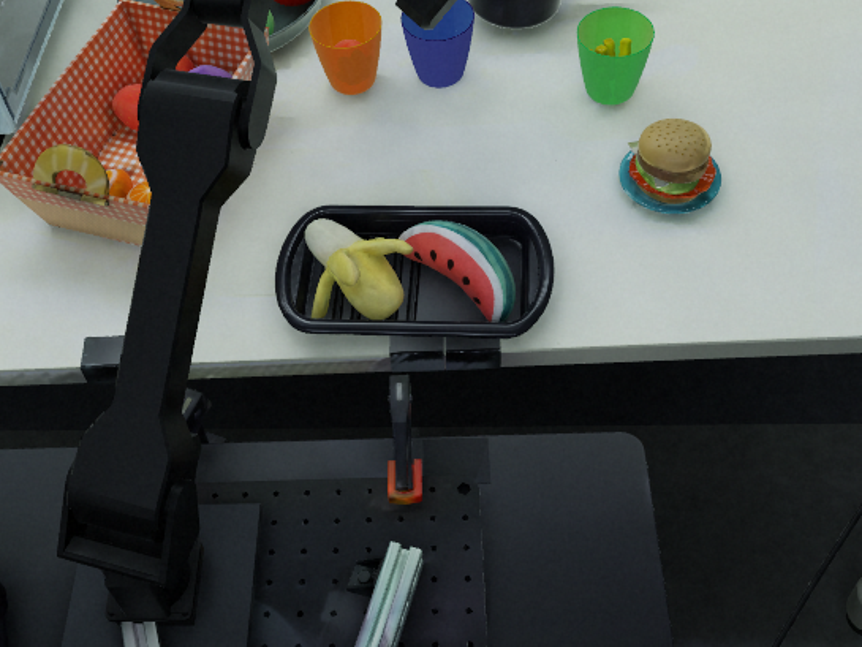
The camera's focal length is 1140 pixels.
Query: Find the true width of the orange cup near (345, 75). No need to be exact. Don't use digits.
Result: Three inches.
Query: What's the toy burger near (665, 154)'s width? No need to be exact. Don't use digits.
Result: Three inches.
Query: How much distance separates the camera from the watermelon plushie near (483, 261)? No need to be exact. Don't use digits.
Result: Forty-one inches.
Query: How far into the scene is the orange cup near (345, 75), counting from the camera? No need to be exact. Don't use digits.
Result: Forty-eight inches.
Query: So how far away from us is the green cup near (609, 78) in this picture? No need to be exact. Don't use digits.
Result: Forty-six inches.
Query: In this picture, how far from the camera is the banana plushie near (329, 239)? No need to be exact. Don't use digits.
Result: Forty-one inches.
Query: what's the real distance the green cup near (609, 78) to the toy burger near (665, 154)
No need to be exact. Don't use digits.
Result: Five inches.
